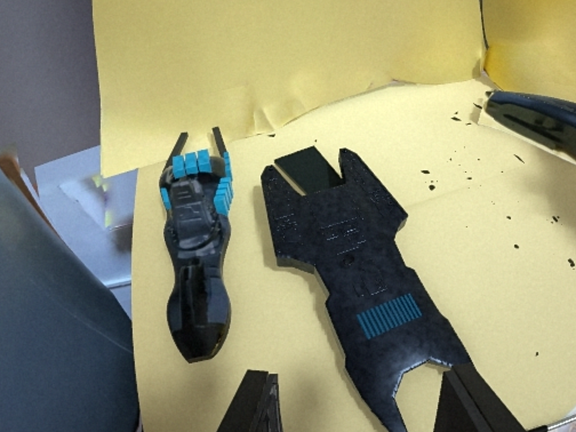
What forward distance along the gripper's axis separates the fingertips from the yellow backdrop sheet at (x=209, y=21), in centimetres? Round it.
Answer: 26 centimeters
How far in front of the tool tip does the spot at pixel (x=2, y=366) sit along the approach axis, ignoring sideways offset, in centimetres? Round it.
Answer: 9 centimeters
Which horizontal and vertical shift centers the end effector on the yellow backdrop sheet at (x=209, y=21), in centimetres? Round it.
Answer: left by 15 centimeters, then up by 25 centimeters
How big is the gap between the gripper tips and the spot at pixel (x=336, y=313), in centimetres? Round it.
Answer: 11 centimeters
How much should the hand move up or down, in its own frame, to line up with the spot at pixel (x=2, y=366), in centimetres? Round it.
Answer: down by 11 centimeters
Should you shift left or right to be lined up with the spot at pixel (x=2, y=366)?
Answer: left
